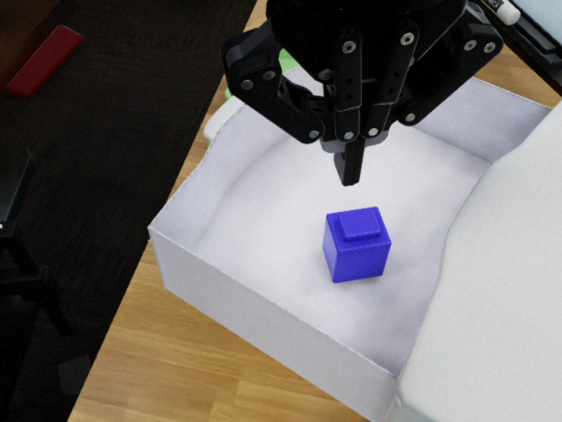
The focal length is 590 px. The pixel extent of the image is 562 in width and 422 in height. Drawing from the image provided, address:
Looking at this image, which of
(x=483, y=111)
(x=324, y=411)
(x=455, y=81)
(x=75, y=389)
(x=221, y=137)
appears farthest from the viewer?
(x=75, y=389)

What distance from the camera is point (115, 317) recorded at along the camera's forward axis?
63.2 centimetres

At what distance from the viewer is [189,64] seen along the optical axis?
6.703 ft

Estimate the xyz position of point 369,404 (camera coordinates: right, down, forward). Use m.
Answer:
(0.050, 0.109, 0.333)

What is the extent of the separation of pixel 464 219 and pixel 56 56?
1.944 m

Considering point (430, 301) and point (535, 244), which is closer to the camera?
point (430, 301)

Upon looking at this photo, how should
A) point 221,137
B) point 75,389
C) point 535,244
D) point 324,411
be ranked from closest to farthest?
1. point 535,244
2. point 221,137
3. point 324,411
4. point 75,389

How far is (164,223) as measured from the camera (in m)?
0.364

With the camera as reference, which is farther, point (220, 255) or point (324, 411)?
point (324, 411)

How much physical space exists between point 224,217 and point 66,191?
4.488ft

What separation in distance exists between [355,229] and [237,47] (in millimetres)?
159

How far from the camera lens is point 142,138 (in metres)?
1.817

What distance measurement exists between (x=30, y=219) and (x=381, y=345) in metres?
1.451

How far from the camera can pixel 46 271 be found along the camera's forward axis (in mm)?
725

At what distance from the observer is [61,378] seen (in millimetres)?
1298

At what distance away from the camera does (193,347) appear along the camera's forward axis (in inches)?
24.09

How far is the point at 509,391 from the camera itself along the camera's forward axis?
0.904ft

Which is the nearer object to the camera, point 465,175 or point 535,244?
point 535,244

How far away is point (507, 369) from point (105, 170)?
5.221 feet

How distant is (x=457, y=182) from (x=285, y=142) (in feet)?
0.462

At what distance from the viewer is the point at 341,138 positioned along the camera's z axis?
11.41 inches

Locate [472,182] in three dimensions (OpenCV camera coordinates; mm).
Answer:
(151, -22, 465)

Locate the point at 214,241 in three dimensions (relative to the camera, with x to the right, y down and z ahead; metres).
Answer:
(-0.048, 0.022, 0.426)
